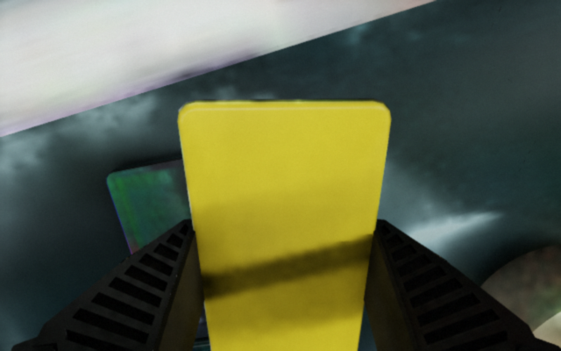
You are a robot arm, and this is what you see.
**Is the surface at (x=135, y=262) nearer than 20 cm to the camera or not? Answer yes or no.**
yes

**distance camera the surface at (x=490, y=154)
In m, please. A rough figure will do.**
About 0.18 m from the camera.

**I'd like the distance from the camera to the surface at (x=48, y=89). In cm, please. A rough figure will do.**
16 cm from the camera.

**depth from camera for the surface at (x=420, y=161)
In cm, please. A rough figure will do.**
18 cm or so.

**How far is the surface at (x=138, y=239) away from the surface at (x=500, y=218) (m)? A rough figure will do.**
Close to 0.17 m.

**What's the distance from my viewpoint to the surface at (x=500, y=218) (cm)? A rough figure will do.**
I'd estimate 19 cm.

